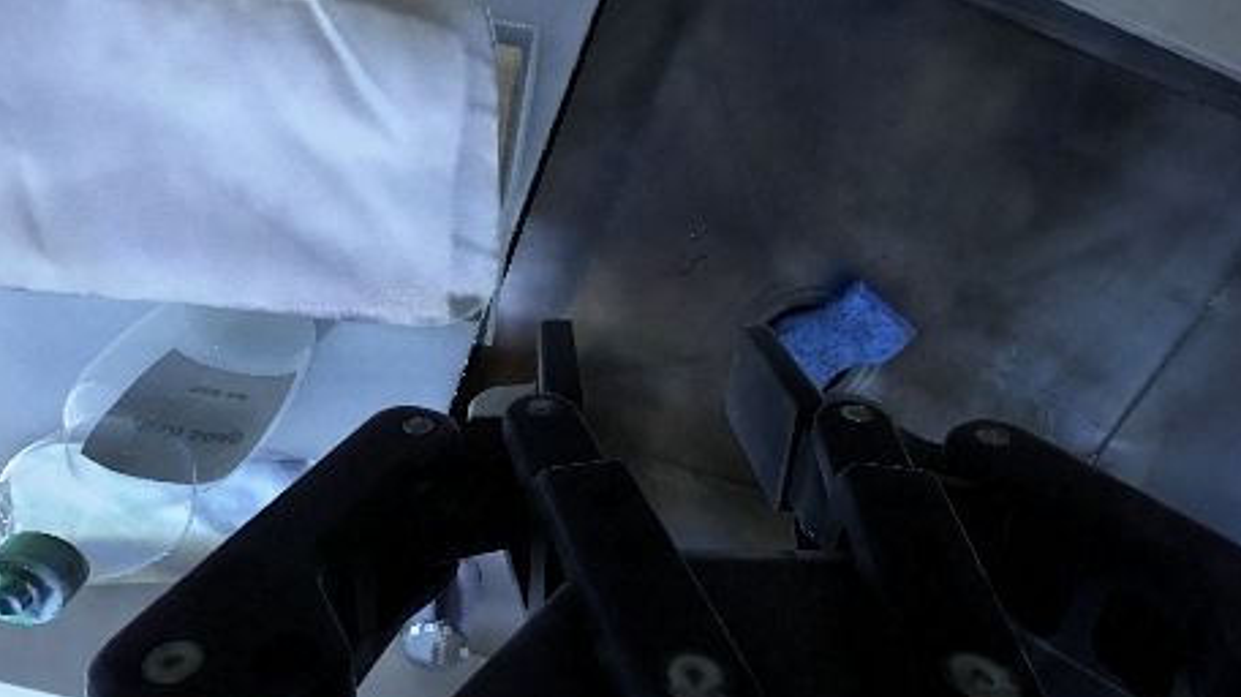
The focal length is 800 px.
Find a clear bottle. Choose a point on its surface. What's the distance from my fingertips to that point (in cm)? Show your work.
Where the fingertips would meet: at (649, 363), depth ≈ 17.1 cm
Clear bottle: at (115, 499), depth ≈ 28.2 cm
Forward = object depth - fingertip depth = 28.2 - 17.1 = 11.1 cm
Right of the fingertips ≈ -17.5 cm
Down from the fingertips ≈ 5.3 cm
Straight-line distance = sqrt(forward^2 + right^2 + down^2) = sqrt(11.1^2 + (-17.5)^2 + 5.3^2) = 21.4 cm
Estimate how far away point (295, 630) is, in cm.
7.9
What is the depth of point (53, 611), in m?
0.262
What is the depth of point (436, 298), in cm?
25.9
